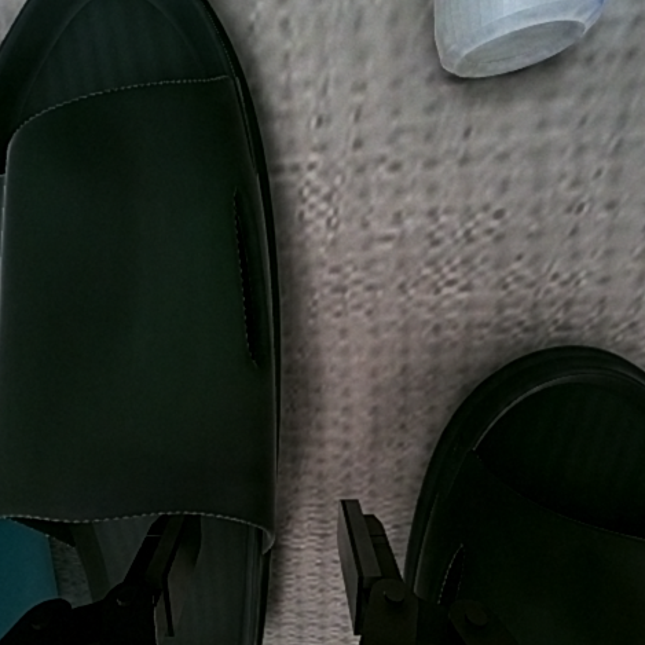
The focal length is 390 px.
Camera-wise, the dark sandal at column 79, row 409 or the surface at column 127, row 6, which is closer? That's the dark sandal at column 79, row 409.
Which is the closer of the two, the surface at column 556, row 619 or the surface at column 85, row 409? The surface at column 85, row 409 is closer to the camera.
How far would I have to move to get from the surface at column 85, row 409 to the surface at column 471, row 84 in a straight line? Best guess: 15.9 centimeters.
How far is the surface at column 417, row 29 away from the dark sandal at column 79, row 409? Approximately 15.9 centimeters.
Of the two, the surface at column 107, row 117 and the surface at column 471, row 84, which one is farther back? It's the surface at column 471, row 84.
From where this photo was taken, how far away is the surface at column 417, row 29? The camera is 14.4 centimeters from the surface at column 417, row 29.
